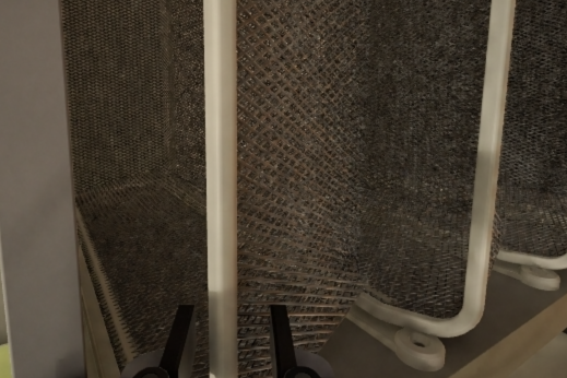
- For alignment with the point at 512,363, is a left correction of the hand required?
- No.
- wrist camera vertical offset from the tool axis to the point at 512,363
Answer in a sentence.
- Shift 11.2 centimetres down to line up.
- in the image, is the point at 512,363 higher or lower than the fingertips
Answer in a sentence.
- In the image, the point at 512,363 appears lower than the fingertips.
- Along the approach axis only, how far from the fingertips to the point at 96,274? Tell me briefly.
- Roughly 16.0 centimetres ahead of the tips.
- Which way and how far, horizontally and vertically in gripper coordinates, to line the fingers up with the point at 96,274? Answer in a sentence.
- Move 13.0 centimetres left and 6.3 centimetres down.
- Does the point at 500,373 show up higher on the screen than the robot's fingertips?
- No.
